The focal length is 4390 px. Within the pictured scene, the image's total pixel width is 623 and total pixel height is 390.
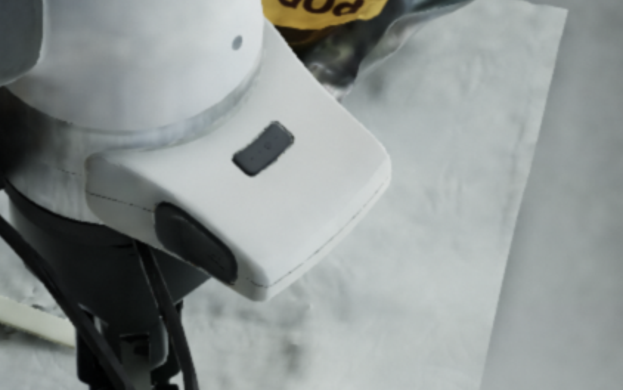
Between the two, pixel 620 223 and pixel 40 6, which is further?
pixel 620 223

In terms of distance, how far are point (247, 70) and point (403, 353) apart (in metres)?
0.25

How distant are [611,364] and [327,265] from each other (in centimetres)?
10.9

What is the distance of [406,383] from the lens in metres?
1.57

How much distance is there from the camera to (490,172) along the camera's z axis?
64.25 inches

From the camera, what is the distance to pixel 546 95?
1.65 meters

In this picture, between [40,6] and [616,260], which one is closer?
[40,6]

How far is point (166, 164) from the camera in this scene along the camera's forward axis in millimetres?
1347

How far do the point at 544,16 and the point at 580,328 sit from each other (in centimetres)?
14.6

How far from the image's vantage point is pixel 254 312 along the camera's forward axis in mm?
1583

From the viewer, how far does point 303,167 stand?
53.47 inches

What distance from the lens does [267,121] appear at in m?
1.36

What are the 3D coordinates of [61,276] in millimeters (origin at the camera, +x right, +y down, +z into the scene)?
(-81, 26, 1416)

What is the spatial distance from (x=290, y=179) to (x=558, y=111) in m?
0.32

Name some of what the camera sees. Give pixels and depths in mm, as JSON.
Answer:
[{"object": "plastic fork", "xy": [16, 312], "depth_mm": 1575}]

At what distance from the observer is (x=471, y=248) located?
160.1 centimetres

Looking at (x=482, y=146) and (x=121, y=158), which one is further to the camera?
(x=482, y=146)

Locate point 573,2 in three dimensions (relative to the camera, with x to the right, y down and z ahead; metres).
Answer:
(0.101, -0.074, 1.688)
